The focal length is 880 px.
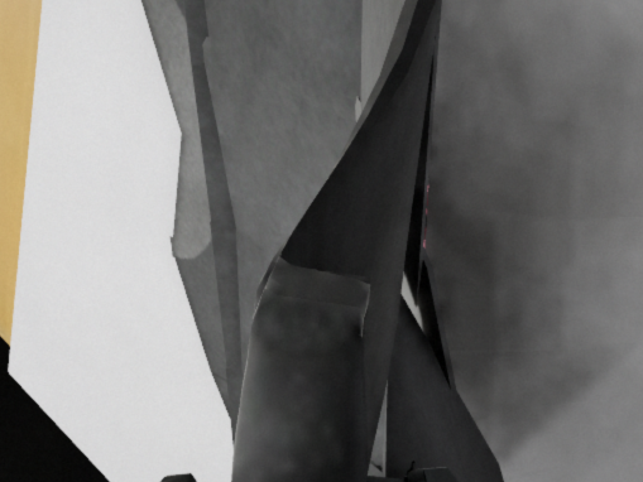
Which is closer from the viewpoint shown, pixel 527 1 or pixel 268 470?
pixel 268 470

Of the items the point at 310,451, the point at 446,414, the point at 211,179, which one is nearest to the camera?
the point at 310,451

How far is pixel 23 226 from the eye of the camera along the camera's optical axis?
0.54 metres

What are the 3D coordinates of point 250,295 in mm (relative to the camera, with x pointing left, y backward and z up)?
(26, -329, -21)

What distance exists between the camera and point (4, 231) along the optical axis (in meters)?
0.59

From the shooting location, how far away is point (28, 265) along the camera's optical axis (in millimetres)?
563

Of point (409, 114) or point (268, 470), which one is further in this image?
point (409, 114)

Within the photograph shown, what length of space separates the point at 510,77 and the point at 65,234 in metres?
0.32

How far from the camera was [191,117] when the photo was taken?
377 millimetres

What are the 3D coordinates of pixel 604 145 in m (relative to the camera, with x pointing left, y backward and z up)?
(-0.085, -0.265, 0.029)

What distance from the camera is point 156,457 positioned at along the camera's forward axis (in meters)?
0.58

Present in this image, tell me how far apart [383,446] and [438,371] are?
0.421ft

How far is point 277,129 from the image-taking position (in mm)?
273

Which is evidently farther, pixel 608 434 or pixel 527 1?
pixel 608 434

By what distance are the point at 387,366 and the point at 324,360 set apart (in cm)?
7.7

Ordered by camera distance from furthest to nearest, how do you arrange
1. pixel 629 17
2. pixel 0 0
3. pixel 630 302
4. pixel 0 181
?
pixel 0 181 > pixel 0 0 > pixel 630 302 > pixel 629 17

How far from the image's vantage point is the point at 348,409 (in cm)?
7.8

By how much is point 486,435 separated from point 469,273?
78 millimetres

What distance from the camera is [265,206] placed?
0.978 feet

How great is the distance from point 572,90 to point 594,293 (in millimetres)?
71

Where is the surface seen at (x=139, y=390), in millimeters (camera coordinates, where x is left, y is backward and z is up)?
(113, -545, -93)

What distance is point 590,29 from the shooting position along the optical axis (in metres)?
0.25
